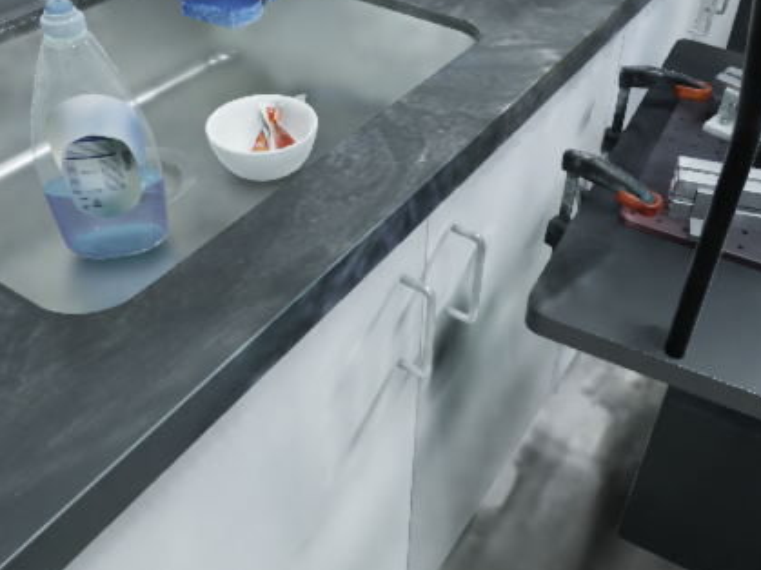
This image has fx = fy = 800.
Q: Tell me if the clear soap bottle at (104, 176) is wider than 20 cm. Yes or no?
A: No.
